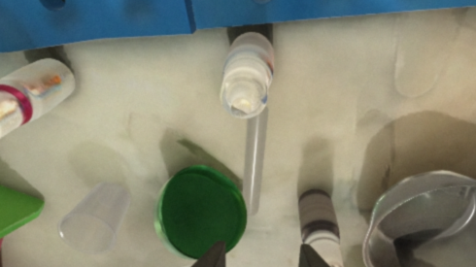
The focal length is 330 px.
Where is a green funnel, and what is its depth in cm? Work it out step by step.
Position in the image: (197, 215)
Edge pixels: (153, 221), (244, 202)
Apparent span = sqrt((244 - 153)^2 + (221 - 202)^2) = 93 px
Actual span ≈ 5.6 cm
Depth = focal length * actual span / apparent span = 330 * 5.6 / 93 = 19.9 cm
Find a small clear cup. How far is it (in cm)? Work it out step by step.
Position in the image: (75, 228)
Edge pixels: (80, 200), (116, 238)
Apparent span = sqrt((116 - 80)^2 + (238 - 200)^2) = 52 px
Actual span ≈ 3.1 cm
Depth = focal length * actual span / apparent span = 330 * 3.1 / 52 = 19.7 cm
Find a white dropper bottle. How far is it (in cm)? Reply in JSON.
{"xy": [36, 83], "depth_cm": 14.7}
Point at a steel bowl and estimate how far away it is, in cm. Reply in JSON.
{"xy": [426, 256], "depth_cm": 22.4}
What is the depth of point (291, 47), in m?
0.16
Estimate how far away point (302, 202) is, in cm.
20.1
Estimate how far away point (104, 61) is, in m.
0.17
